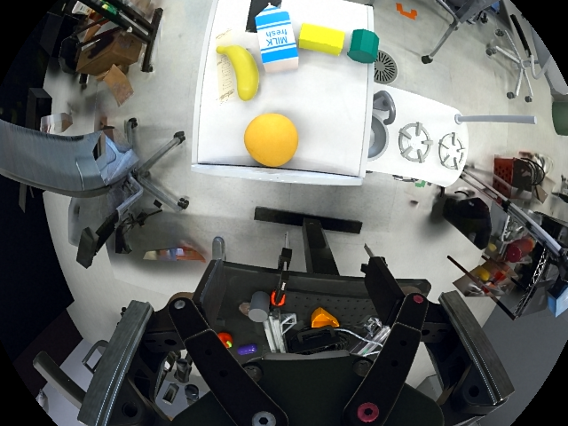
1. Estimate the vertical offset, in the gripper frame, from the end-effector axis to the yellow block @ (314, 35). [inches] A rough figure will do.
9 up
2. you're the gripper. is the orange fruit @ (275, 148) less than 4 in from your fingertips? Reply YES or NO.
NO
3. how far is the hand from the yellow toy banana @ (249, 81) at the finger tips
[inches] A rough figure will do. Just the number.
9
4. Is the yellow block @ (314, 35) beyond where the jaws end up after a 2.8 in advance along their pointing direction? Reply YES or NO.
YES
